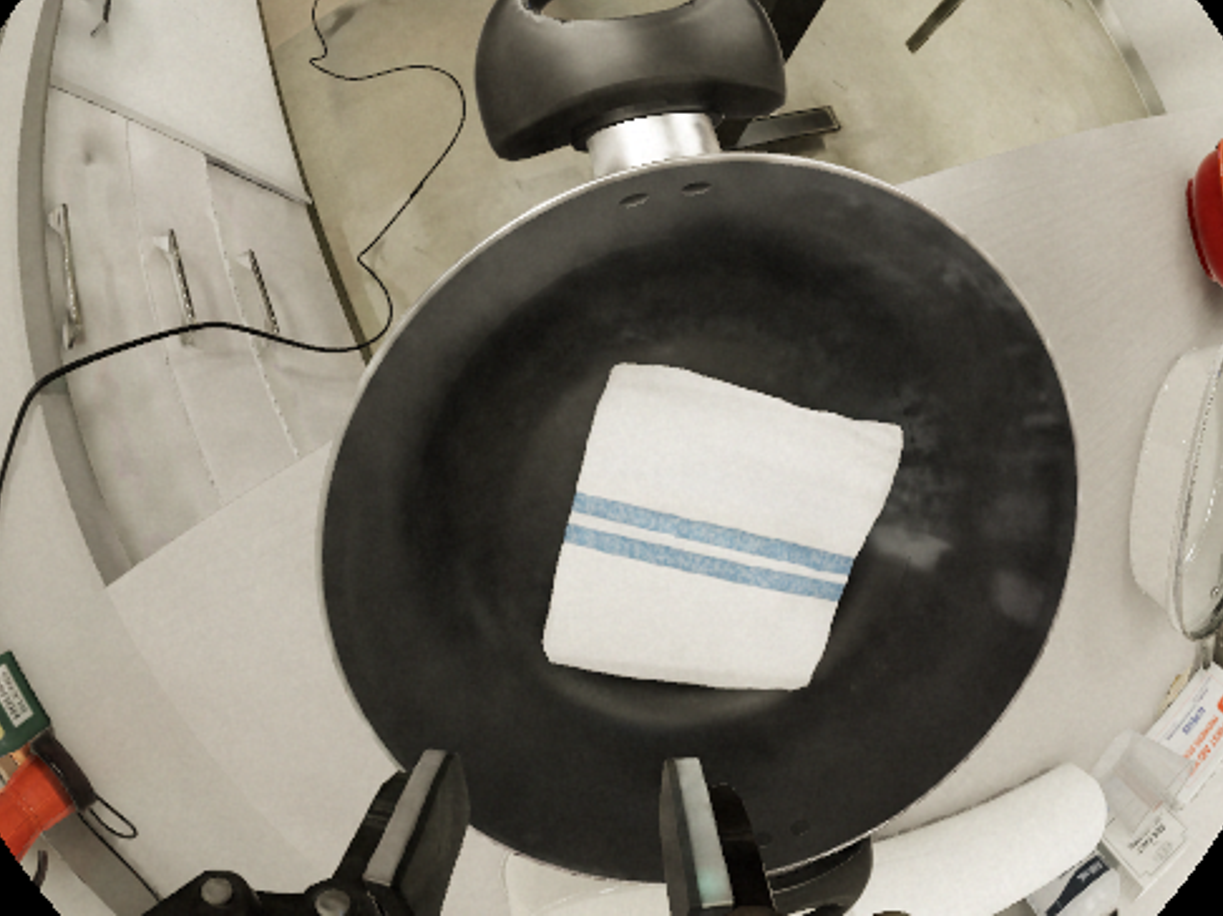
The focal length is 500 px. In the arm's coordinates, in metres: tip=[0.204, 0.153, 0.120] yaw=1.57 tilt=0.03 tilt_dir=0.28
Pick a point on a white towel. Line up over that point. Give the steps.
White towel: at (678, 476)
Where the gripper would land: (585, 549)
Gap right in the image ≈ 0.040 m
Gap up in the image ≈ 0.034 m
Image right, in the arm's axes = (cos(yaw), sin(yaw)) = (cos(1.57), sin(1.57)) = (0.001, 1.000)
Image up, in the arm's axes = (-sin(yaw), cos(yaw)) = (-1.000, 0.001)
Move = gap right · image right + gap up · image up = 0.040 · (0.001, 1.000) + 0.034 · (-1.000, 0.001) = (-0.034, 0.040) m
Target = tip + move = (0.204, 0.153) + (-0.034, 0.040) = (0.170, 0.193) m
Distance to move = √((-0.034)² + 0.040²) = 0.052 m
Lined up already (within 0.02 m)? 0.052 ≥ 0.02, so no
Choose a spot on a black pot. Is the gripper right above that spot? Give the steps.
Black pot: at (897, 713)
Where the gripper would land: (585, 549)
Gap right in the image ≈ 0.140 m
Gap up in the image ≈ -0.067 m
Image right, in the arm's axes = (cos(yaw), sin(yaw)) = (cos(1.57), sin(1.57)) = (0.001, 1.000)
Image up, in the arm's axes = (-sin(yaw), cos(yaw)) = (-1.000, 0.001)
Move = gap right · image right + gap up · image up = 0.140 · (0.001, 1.000) + (-0.067) · (-1.000, 0.001) = (0.067, 0.140) m
Target = tip + move = (0.204, 0.153) + (0.067, 0.140) = (0.271, 0.293) m
Distance to move = √(0.067² + 0.140²) = 0.155 m
Lined up (within 0.02 m)? 0.155 ≥ 0.02, so no
